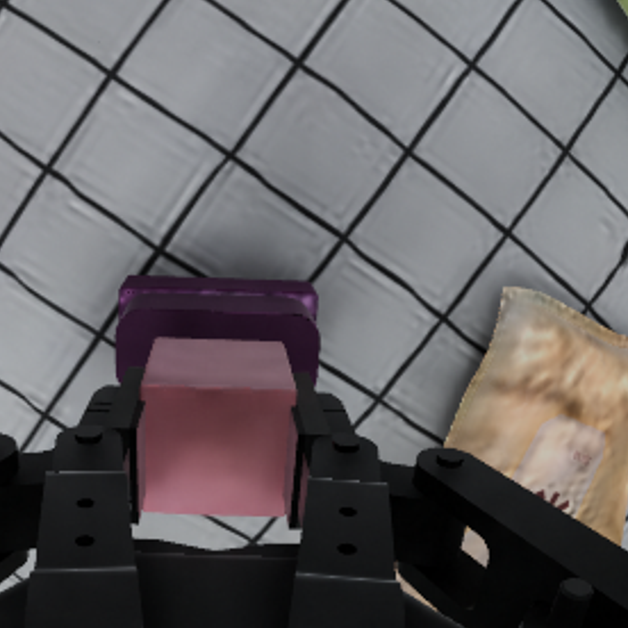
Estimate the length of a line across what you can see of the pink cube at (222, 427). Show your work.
Real size ≈ 3.0 cm
Edge pixels: (146, 425), (288, 430)
Size in pixels = √((288 - 146)² + (430 - 425)²) = 142 px
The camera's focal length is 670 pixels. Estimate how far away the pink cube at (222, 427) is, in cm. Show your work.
Distance = focal length × real size / size in pixels = 670 × 3.0 / 142 = 14.2 cm
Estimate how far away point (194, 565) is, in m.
0.08
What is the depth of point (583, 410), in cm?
20.9
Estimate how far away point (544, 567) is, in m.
0.08
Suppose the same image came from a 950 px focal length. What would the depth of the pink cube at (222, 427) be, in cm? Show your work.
Distance = focal length × real size / size in pixels = 950 × 3.0 / 142 = 20.1 cm
